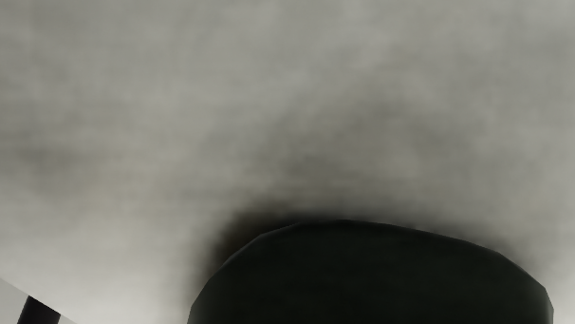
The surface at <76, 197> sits 6.9 cm from the camera.
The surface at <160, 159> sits 6.3 cm from the camera.
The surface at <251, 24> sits 4.9 cm from the camera.
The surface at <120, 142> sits 6.1 cm from the camera.
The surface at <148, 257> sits 8.2 cm from the camera.
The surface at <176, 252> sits 8.0 cm from the camera.
